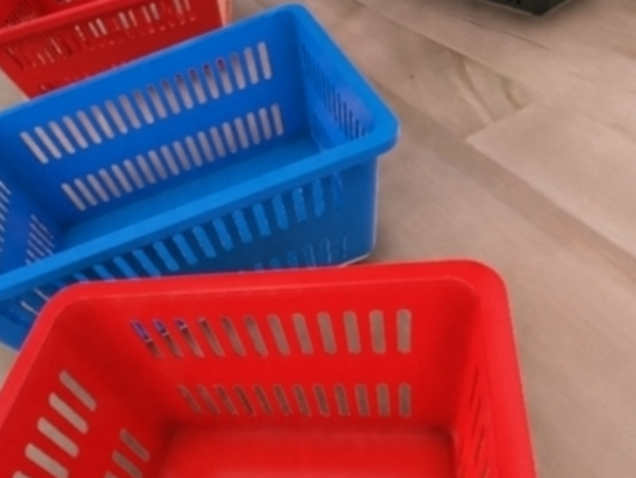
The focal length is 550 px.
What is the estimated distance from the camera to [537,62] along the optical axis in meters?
0.279

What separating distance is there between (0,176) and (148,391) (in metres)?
0.130

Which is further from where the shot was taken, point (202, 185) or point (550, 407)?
point (202, 185)

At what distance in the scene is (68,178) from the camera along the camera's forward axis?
0.827ft

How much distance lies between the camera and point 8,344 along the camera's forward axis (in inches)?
7.03

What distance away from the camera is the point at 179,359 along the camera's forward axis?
154 mm

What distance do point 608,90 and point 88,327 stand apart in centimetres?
23.6

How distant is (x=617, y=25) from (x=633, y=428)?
218mm

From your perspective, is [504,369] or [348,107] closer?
[504,369]

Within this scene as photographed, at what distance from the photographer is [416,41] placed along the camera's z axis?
0.319 m

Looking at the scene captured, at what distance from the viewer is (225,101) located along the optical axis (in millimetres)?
253

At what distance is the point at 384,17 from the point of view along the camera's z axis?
1.146ft

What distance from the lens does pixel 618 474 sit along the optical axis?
145 mm

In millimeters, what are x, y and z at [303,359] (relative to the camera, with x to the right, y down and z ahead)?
(-4, 32, 147)

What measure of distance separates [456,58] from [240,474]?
236 millimetres

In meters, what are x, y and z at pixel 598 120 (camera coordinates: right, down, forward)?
(0.119, -0.050, 0.240)

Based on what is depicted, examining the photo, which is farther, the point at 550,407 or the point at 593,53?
the point at 593,53

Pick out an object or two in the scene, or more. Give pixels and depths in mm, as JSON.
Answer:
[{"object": "blue basket", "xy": [201, 224], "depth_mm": 167}]
